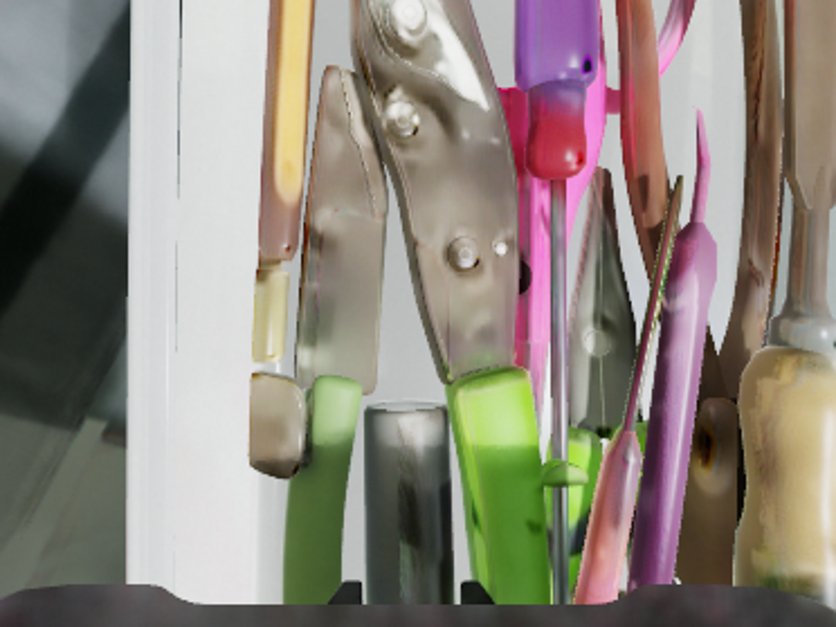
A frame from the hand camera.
Input: need to line up on the wood handled chisel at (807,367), how much each way
Output: Right 86 millimetres, up 52 millimetres
Input: What is the projected distance from the fingertips to the wood handled chisel along the approach direction?
Output: Approx. 8 millimetres
